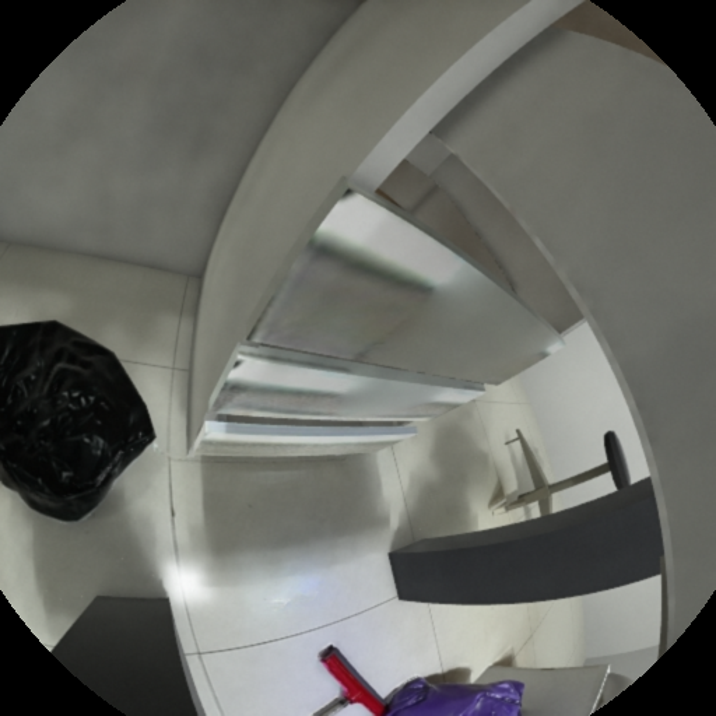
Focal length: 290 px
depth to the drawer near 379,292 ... 7 in
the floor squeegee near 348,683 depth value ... 14 in
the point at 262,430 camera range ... 14 in
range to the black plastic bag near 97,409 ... 12 in
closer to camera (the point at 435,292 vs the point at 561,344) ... the point at 435,292
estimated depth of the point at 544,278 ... 14 in
